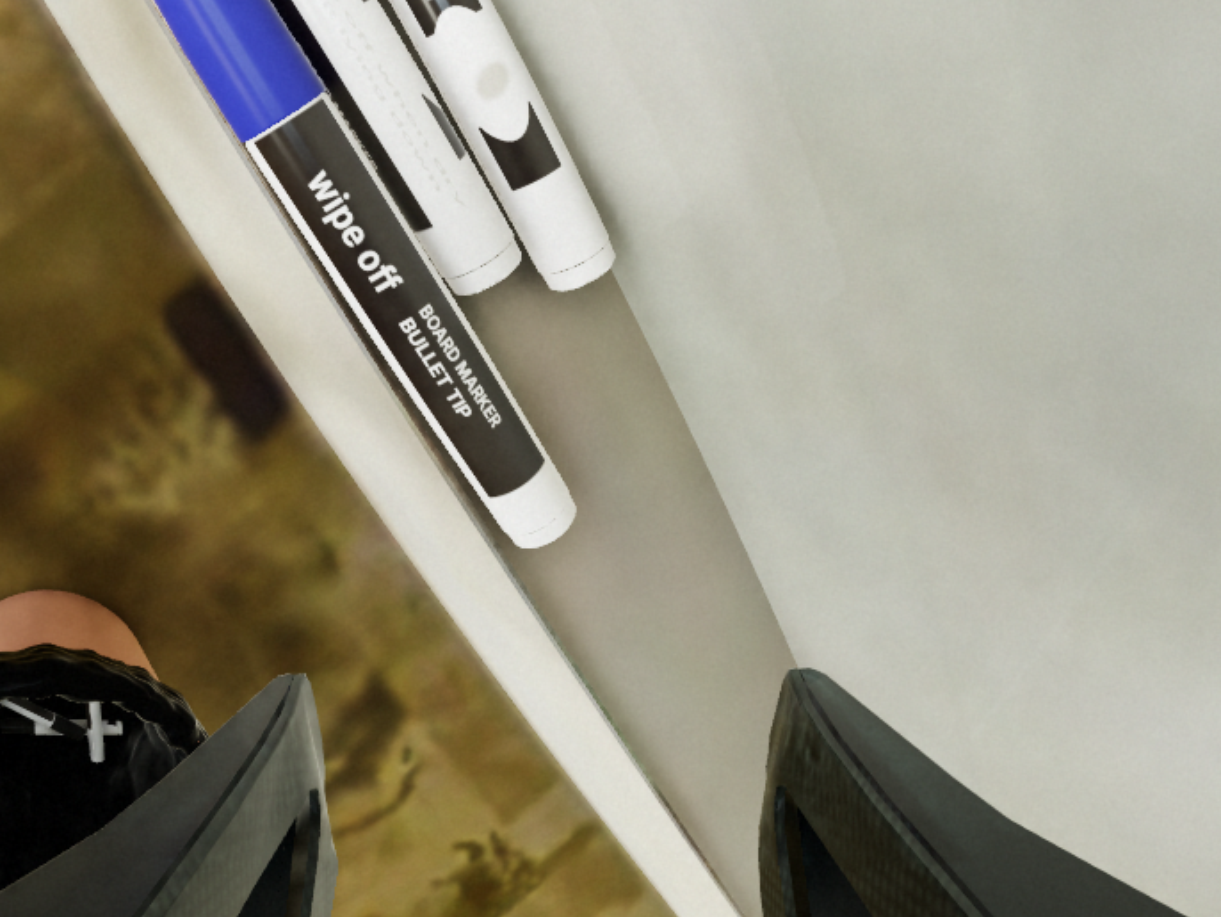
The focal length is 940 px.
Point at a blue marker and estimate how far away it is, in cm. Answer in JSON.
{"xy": [365, 246], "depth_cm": 16.3}
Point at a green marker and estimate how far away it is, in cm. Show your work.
Location: (495, 127)
Opposite edges: (431, 76), (507, 34)
Span in pixels = √((507 − 431)² + (76 − 34)²) = 87 px
Actual span ≈ 1.7 cm
Distance = focal length × actual span / span in pixels = 940 × 1.7 / 87 = 18.4 cm
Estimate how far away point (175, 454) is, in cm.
95.8
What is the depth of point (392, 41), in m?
0.159
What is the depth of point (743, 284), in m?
0.168
